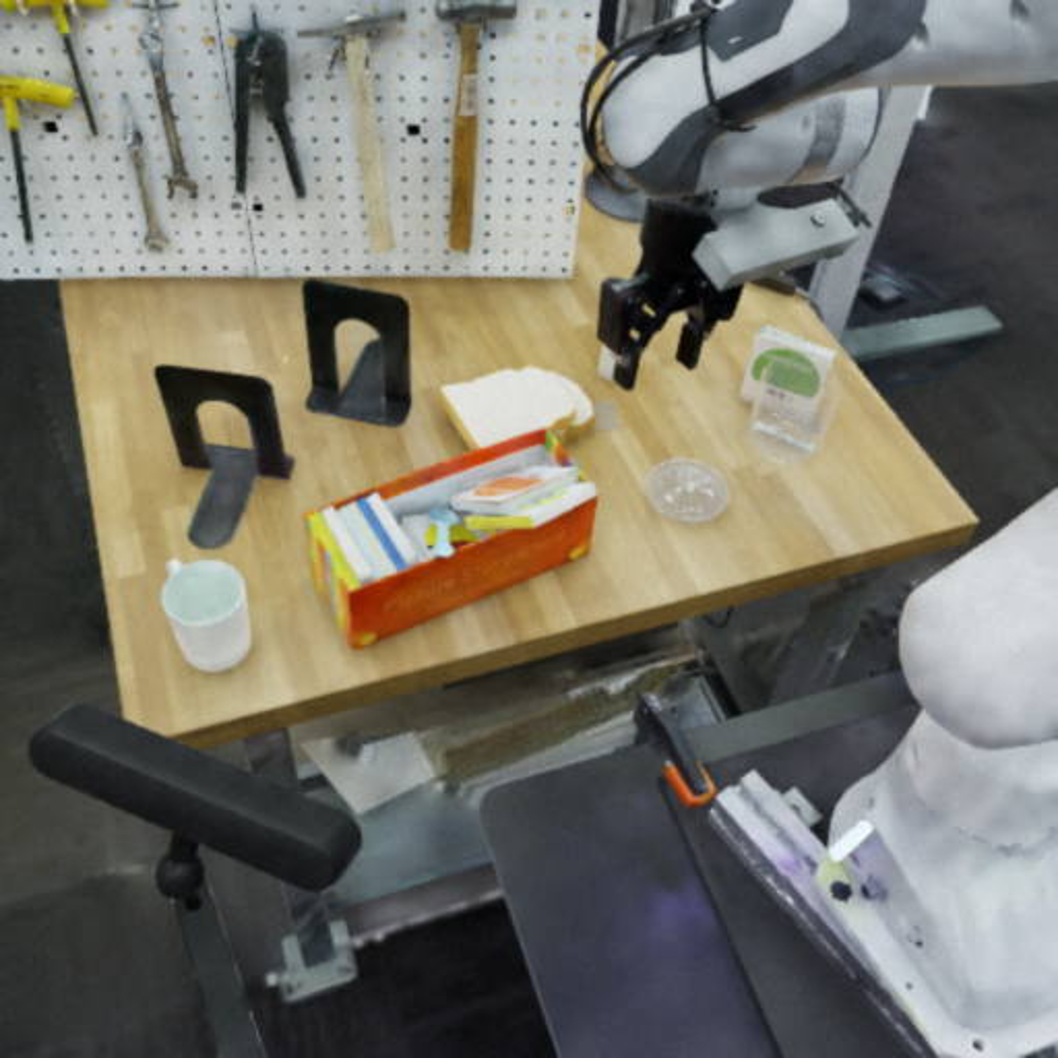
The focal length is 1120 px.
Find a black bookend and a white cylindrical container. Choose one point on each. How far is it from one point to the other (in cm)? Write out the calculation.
Black bookend: at (180, 395), depth: about 112.8 cm
White cylindrical container: at (201, 608), depth: about 107.3 cm
Difference in the image plane: about 21.3 cm
Depth difference = 112.8 - 107.3 = 5.5 cm
Distance = sqrt(difference in the image plane^2 + depth difference^2) = sqrt(21.3^2 + 5.5^2) = 22.0 cm
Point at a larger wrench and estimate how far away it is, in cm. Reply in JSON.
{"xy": [164, 104], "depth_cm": 121.6}
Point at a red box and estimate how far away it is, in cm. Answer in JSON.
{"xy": [439, 594], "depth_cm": 107.9}
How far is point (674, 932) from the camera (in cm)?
89.0
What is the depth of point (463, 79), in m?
1.218
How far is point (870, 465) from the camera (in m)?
1.279
